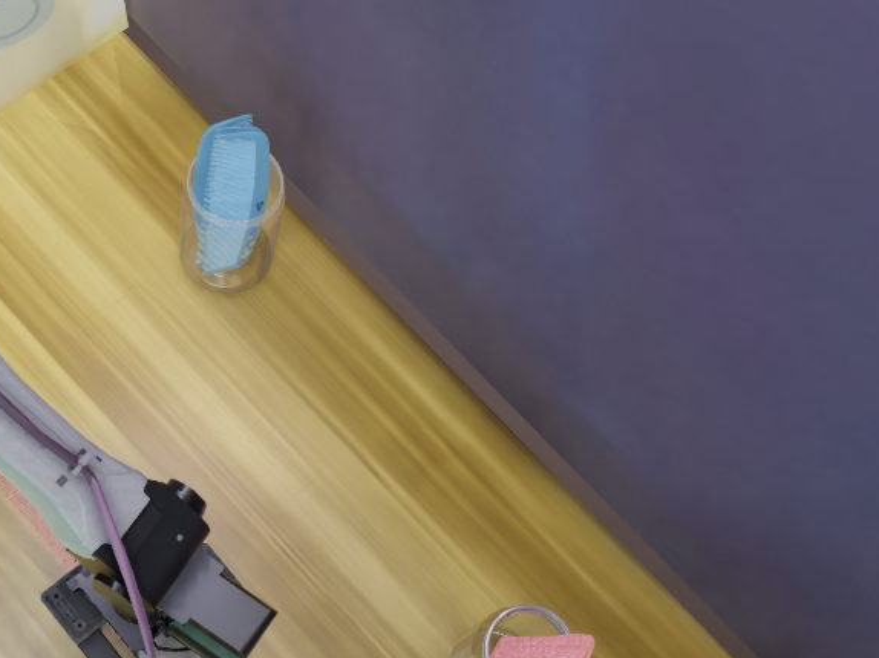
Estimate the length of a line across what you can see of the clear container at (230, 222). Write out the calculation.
Actual size ≈ 8.9 cm
Edges: (180, 219), (280, 226)
Size in pixels = √((280 - 180)² + (226 - 219)²) = 100 px
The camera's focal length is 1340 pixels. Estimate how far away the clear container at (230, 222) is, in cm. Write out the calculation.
Depth = focal length × actual size / size in pixels = 1340 × 8.9 / 100 = 119.3 cm
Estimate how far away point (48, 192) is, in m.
1.31
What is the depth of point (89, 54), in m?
1.38
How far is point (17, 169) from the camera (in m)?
1.32
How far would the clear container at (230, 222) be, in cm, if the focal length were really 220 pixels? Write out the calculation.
Depth = focal length × actual size / size in pixels = 220 × 8.9 / 100 = 19.6 cm
